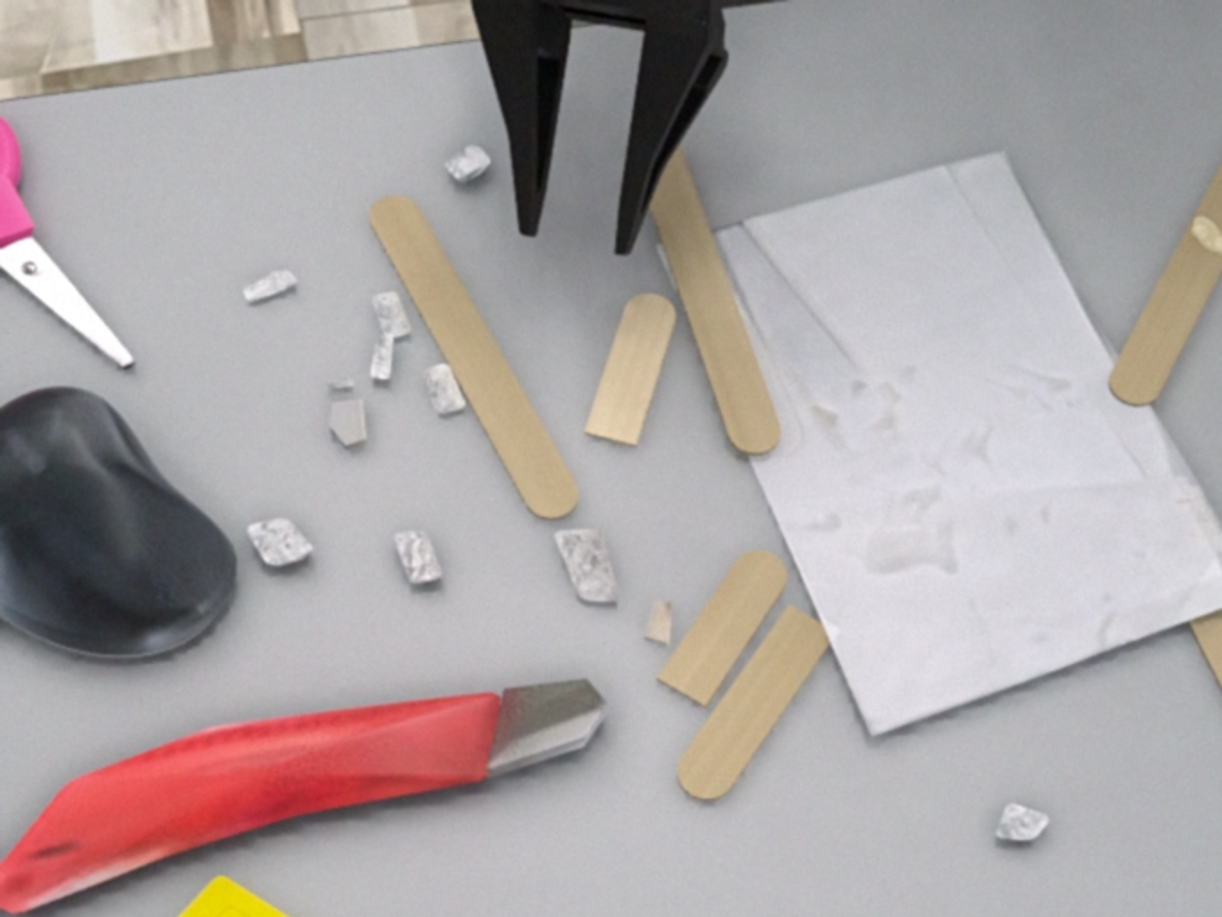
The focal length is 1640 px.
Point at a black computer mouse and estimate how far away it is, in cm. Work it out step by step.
Pixel: (106, 521)
Edge pixels: (118, 412), (118, 656)
Span in the image = 656 - 412 = 244 px
Physical span ≈ 8.3 cm
Depth = focal length * physical span / span in the image = 1640 * 8.3 / 244 = 55.8 cm
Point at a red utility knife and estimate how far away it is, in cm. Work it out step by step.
Pixel: (218, 779)
Edge pixels: (12, 849), (591, 683)
Span in the image = sqrt((591 - 12)^2 + (849 - 683)^2) = 602 px
Physical span ≈ 18.3 cm
Depth = focal length * physical span / span in the image = 1640 * 18.3 / 602 = 49.9 cm
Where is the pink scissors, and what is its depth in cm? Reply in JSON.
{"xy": [13, 214], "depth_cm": 59.3}
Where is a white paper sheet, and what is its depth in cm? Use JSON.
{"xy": [925, 576], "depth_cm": 56.4}
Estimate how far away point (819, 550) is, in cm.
56.6
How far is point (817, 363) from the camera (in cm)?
59.9
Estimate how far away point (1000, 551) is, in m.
0.570
